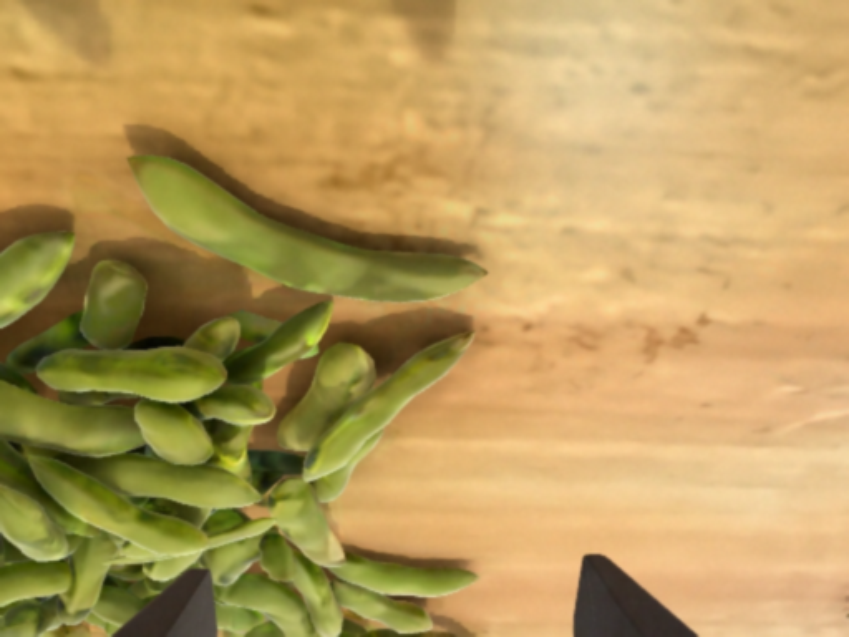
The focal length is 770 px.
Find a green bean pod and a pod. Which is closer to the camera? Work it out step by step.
Green bean pod: pixel (221, 214), depth ≈ 14.3 cm
Pod: pixel (436, 364), depth ≈ 17.3 cm
Comparison: 14.3 < 17.3
Answer: green bean pod
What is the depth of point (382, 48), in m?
0.13
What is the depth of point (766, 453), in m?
0.22
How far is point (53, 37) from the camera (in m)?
0.12
